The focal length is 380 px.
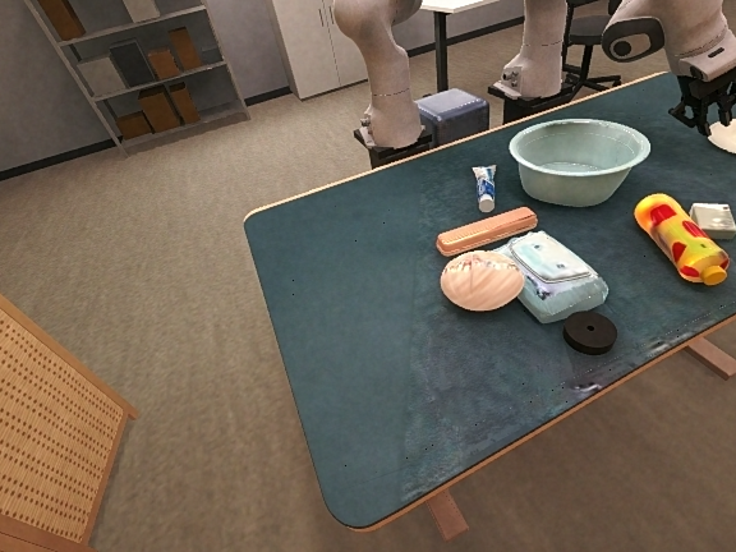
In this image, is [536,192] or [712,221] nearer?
[712,221]

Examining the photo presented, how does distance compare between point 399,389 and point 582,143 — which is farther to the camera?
point 582,143

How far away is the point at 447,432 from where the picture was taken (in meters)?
0.481

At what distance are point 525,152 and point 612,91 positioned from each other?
55.4 cm

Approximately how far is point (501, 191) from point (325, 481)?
2.256 ft

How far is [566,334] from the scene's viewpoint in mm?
537

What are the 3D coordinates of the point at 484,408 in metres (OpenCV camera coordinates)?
(0.154, 0.173, 0.496)

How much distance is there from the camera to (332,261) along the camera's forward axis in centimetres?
77.6

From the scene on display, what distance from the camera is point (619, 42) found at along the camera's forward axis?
0.722 m

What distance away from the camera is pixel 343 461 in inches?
18.81

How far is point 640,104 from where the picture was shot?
104.9 cm

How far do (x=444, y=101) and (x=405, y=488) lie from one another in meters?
1.154

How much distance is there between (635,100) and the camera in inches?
42.20

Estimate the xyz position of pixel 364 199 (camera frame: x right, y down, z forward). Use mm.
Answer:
(-6, -185, 929)

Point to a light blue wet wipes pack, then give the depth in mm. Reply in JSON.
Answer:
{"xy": [556, 285], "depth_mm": 561}

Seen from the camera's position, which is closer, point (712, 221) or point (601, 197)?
point (712, 221)

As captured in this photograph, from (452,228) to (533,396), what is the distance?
0.391 meters

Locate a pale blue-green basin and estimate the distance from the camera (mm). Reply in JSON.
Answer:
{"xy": [596, 148], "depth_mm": 840}

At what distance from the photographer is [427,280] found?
0.687 meters
